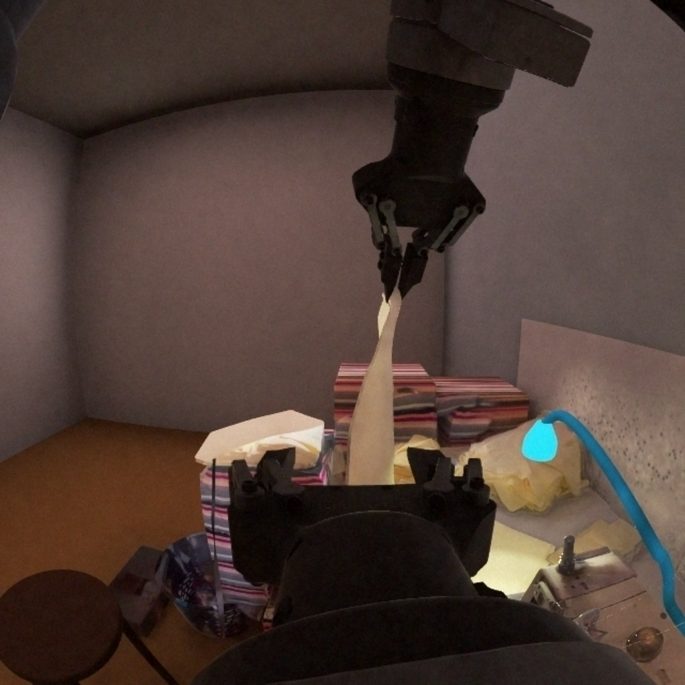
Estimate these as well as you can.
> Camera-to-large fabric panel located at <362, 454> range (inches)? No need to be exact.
10 inches
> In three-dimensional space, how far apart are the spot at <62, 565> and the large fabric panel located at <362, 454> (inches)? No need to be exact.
68 inches
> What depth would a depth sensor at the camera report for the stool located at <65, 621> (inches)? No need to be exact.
17 inches
